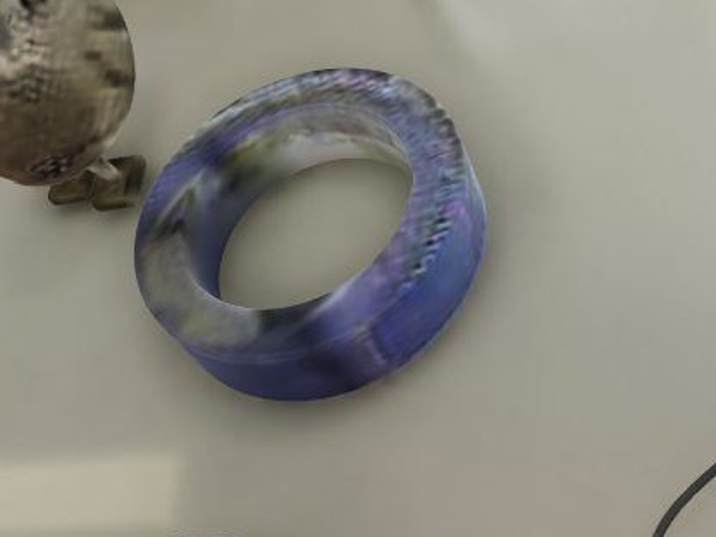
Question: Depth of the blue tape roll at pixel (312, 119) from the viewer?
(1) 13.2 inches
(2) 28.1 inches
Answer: (1)

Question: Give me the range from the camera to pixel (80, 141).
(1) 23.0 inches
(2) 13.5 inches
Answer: (2)

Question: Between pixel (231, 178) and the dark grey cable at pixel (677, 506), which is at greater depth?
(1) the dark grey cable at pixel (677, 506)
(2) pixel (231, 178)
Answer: (2)

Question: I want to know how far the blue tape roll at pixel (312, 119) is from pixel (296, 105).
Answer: 0.3 inches

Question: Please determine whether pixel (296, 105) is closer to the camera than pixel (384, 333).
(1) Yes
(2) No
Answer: (2)

